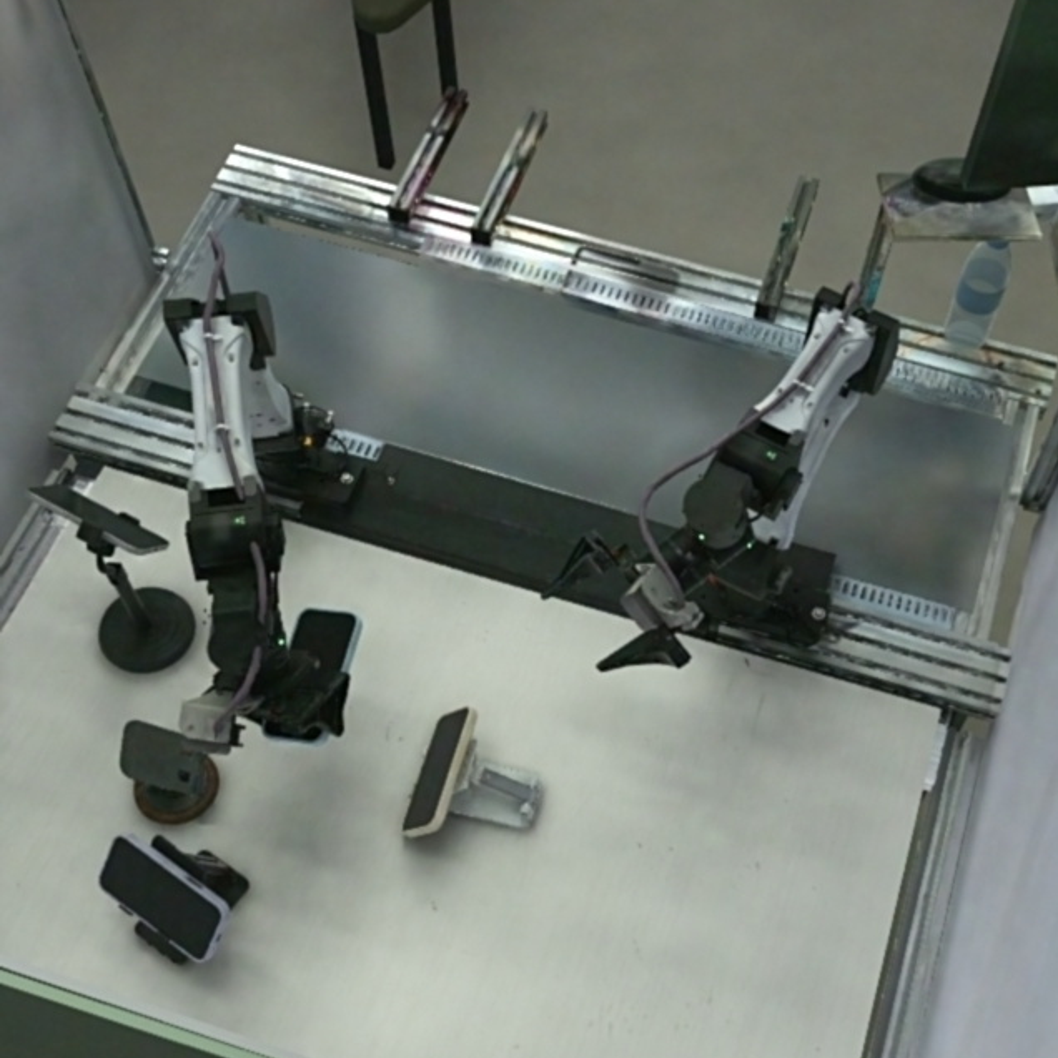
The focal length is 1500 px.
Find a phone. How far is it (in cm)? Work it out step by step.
Location: (454, 729)
Edges: (418, 834), (461, 707)
Apparent span = sqrt((461 - 418)^2 + (834 - 707)^2) = 134 px
Actual span: about 15.5 cm
Distance = focal length * actual span / apparent span = 1500 * 15.5 / 134 = 173.5 cm
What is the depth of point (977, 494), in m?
1.932
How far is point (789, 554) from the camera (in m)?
1.857
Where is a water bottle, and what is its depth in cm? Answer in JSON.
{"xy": [973, 298], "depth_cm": 195.1}
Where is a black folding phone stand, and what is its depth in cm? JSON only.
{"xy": [220, 885], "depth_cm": 164.7}
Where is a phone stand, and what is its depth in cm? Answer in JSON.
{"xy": [165, 769], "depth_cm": 163.2}
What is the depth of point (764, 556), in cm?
168.5
